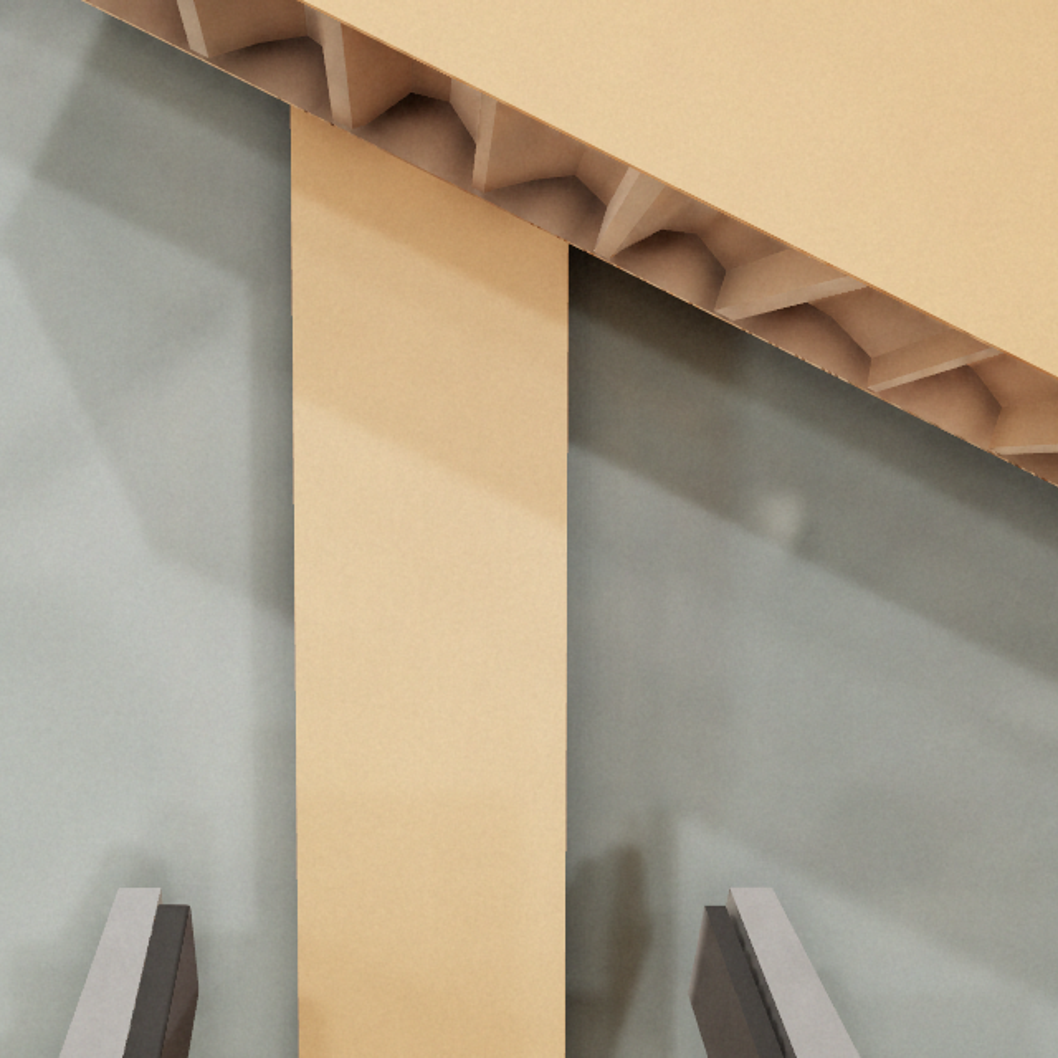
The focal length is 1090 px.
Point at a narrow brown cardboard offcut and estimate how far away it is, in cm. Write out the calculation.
Location: (458, 473)
Edges: (294, 581), (566, 581)
Size in pixels = 566 - 294 = 272 px
True size ≈ 2.6 cm
Distance = focal length * true size / size in pixels = 1090 * 2.6 / 272 = 10.4 cm
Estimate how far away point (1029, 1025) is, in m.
0.131
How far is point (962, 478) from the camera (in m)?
0.128
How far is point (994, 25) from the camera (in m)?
0.074
